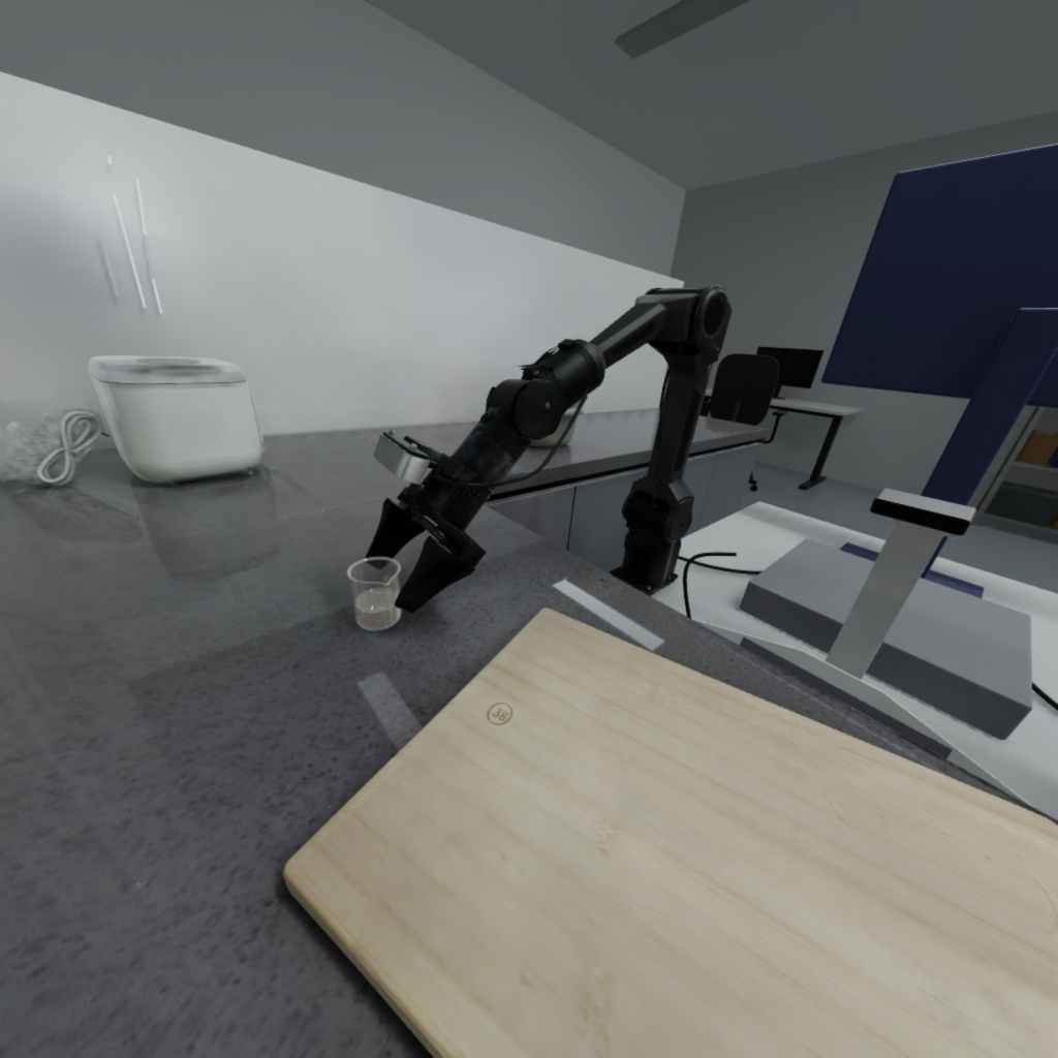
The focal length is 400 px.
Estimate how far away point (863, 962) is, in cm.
18.7
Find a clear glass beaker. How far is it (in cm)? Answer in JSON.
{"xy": [372, 588], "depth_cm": 36.9}
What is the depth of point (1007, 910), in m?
0.209
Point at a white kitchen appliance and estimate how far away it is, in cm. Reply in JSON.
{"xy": [206, 431], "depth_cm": 68.5}
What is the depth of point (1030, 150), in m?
0.560
